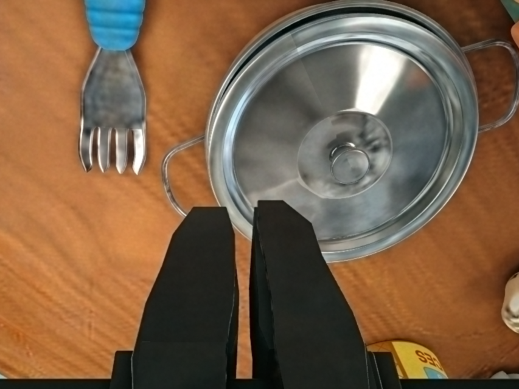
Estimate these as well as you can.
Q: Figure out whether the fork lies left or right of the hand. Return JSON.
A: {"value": "left"}
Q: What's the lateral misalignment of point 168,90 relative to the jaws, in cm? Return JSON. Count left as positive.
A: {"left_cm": 2.5}
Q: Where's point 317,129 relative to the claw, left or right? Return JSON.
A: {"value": "right"}
